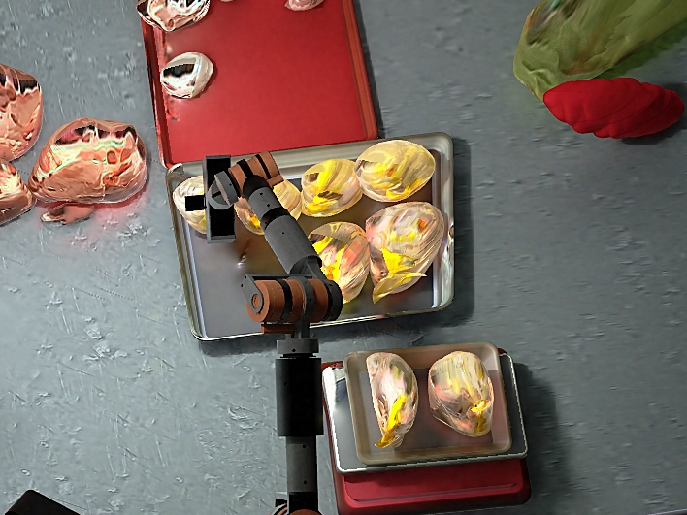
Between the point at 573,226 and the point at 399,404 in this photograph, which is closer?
the point at 399,404

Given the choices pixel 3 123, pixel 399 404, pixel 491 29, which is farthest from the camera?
pixel 491 29

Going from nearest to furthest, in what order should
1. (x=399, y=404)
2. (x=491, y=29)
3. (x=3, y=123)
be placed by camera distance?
1. (x=399, y=404)
2. (x=3, y=123)
3. (x=491, y=29)

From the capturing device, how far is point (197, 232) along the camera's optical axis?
15.283 ft

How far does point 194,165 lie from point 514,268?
2.019 feet

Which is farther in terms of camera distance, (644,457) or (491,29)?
(491,29)

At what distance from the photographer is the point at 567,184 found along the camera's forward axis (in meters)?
4.768

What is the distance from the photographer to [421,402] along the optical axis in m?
4.432

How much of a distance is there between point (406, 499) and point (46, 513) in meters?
0.874

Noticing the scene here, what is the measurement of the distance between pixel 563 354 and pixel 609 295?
0.496 feet

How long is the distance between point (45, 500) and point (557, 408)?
1.178 meters

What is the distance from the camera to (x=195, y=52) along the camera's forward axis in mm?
4772

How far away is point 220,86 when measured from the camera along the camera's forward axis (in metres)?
4.791

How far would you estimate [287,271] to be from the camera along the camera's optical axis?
4.075 metres

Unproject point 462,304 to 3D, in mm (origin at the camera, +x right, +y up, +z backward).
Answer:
(216, -85, -4646)

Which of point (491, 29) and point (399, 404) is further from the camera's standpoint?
point (491, 29)

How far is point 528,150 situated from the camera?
4792 millimetres

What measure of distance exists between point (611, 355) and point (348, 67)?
0.746 meters

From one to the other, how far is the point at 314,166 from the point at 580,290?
0.546 meters

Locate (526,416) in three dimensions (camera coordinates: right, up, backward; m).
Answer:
(0.327, -0.284, -4.563)

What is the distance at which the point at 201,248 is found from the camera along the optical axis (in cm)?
464.5

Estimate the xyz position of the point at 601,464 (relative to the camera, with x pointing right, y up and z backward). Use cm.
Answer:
(45.7, -36.7, -453.6)

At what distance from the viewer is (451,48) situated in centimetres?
487.1
